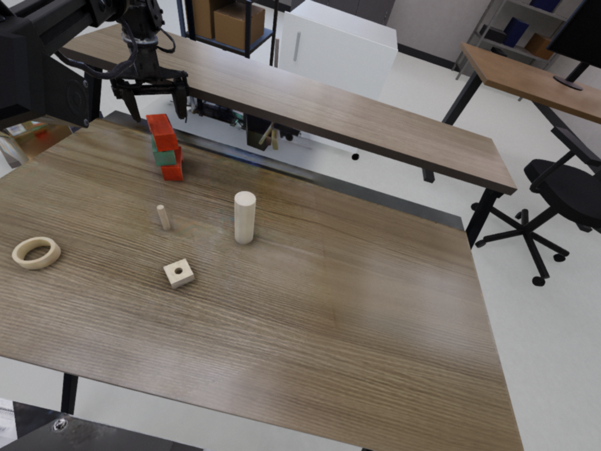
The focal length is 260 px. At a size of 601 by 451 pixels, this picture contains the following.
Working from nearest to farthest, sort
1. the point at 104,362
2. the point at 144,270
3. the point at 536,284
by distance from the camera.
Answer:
1. the point at 104,362
2. the point at 144,270
3. the point at 536,284

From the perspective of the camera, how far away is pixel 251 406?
293 millimetres

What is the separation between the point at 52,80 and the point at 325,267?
0.36 m

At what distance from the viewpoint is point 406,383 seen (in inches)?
13.15

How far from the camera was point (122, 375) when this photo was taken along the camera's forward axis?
0.29 m

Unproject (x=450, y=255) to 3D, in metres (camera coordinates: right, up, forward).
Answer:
(0.295, -0.057, 0.492)

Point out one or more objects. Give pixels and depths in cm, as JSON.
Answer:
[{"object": "green block", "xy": [170, 160], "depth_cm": 45.4}, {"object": "square wooden block", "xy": [177, 281], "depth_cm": 35.1}, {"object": "orange-red block", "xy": [159, 124], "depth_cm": 43.0}]

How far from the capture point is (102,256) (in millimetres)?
371

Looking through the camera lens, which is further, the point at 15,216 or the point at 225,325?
the point at 15,216

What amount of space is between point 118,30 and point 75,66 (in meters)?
0.40

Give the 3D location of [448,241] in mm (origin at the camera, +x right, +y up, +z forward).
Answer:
(303, -32, 514)

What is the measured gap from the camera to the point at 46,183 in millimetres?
429

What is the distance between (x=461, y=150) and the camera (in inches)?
19.02

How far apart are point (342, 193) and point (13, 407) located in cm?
51.7

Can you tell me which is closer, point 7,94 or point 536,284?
point 7,94

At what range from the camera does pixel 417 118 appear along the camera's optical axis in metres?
0.53

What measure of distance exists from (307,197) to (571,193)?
1.55 m

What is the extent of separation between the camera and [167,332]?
0.33 meters
